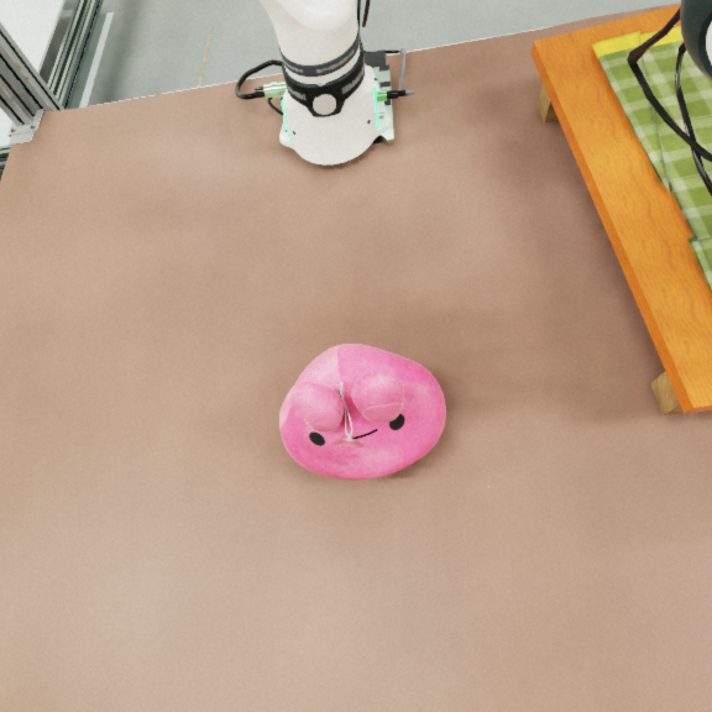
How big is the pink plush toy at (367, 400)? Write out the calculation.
Actual size ≈ 15.4 cm
Edge pixels: (341, 479), (384, 351)
Apparent size = √((384 - 341)² + (479 - 351)²) = 135 px
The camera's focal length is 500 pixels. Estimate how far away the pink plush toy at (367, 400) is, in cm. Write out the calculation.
Depth = focal length × actual size / apparent size = 500 × 15.4 / 135 = 57.0 cm
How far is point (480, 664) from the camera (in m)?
0.53
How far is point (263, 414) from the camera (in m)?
0.70
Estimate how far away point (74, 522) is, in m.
0.70
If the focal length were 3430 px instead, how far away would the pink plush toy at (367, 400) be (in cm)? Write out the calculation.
Depth = focal length × actual size / apparent size = 3430 × 15.4 / 135 = 391.3 cm
